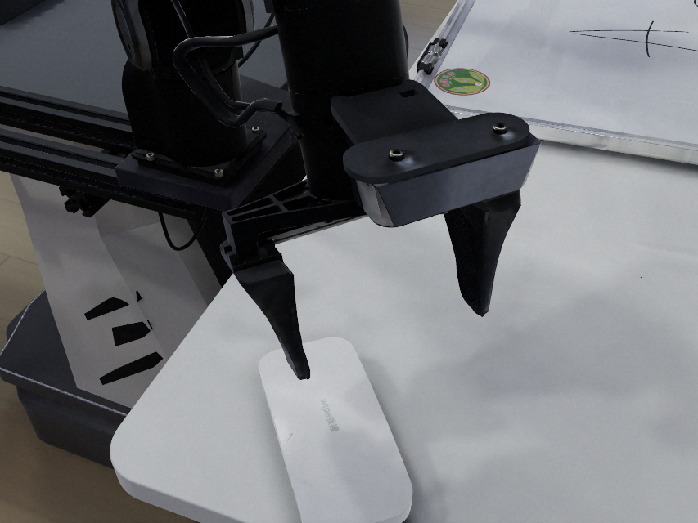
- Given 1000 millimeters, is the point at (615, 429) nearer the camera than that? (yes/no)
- Yes.
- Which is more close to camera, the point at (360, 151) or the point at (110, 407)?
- The point at (360, 151).
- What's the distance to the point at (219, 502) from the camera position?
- Approx. 416 millimeters.
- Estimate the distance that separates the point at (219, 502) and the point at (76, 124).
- Approx. 493 millimeters.
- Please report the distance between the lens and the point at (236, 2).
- Approx. 572 millimeters.
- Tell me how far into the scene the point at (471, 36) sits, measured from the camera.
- Approx. 811 millimeters.
